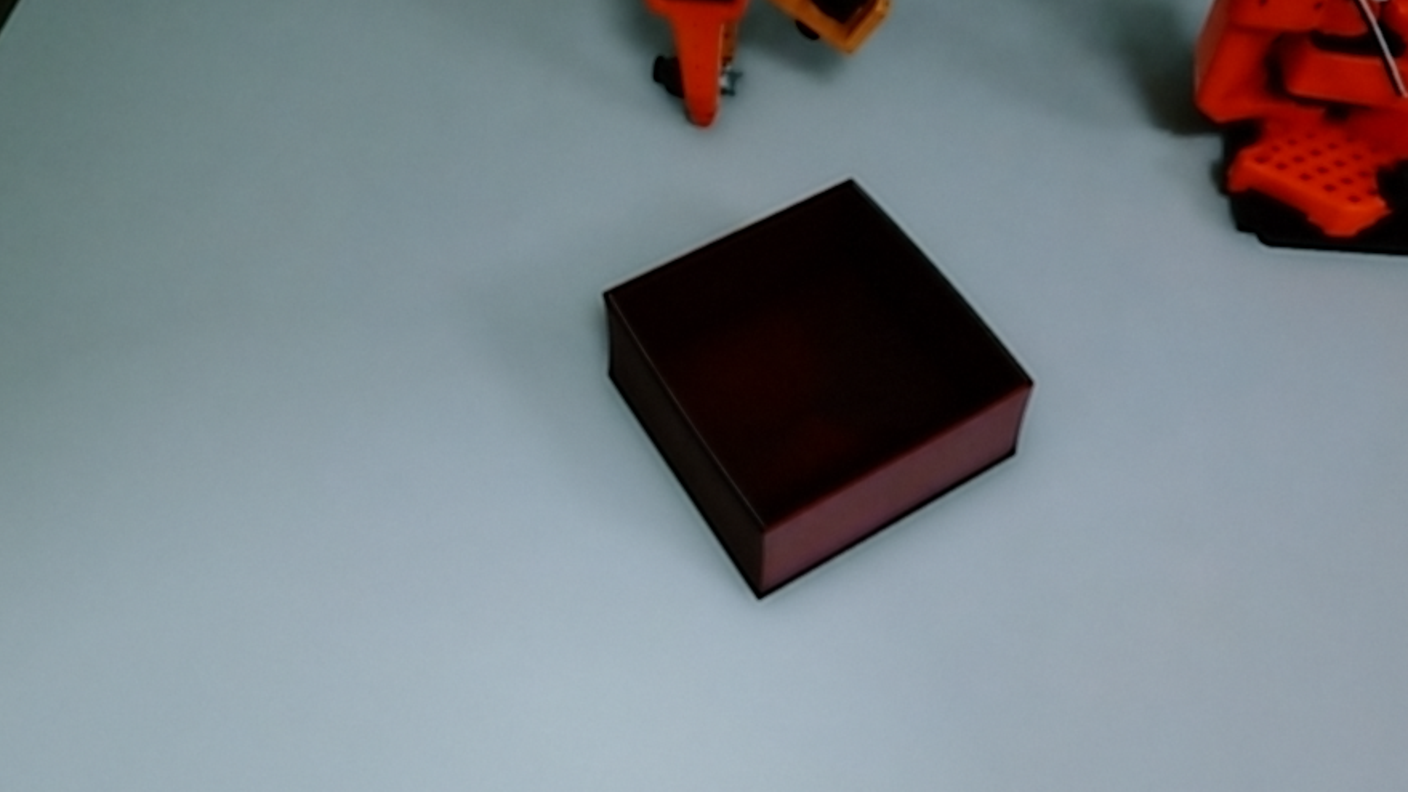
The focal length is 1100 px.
Looking at the dark red box @ 787,401, how wide is it? Use a full sentence. The real width of the dark red box @ 787,401 is roughly 5.1 in.
Depth to the dark red box @ 787,401, please. Use a full sentence. The photo places the dark red box @ 787,401 at a depth of 17.7 in.
